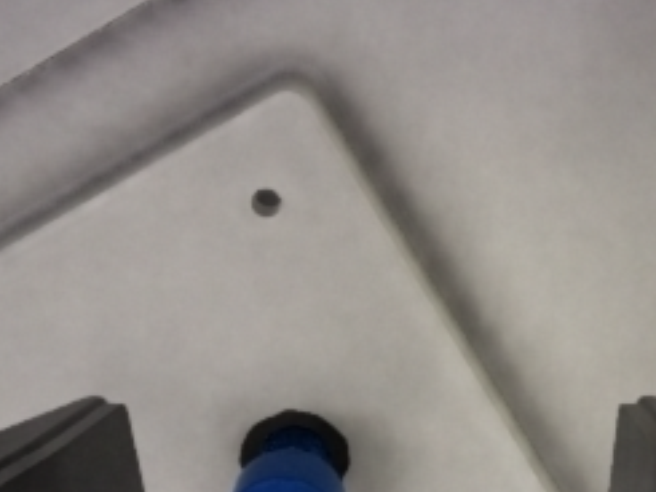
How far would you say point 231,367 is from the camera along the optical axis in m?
0.20

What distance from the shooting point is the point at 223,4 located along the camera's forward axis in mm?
192

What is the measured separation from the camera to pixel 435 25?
0.628 feet

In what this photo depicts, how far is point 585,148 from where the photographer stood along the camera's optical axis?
19.5 centimetres

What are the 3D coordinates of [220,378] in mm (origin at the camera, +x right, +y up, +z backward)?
(-13, -16, -196)

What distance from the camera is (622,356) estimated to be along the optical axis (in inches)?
7.96

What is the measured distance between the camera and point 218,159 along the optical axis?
0.618ft

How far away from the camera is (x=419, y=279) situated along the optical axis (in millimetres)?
192

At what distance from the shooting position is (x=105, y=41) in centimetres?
19.4

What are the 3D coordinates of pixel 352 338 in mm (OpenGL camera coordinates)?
(3, -11, -194)

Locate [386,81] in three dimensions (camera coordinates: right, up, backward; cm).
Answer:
(0.7, 1.9, -19.4)

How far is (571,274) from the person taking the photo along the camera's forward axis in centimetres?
19.9
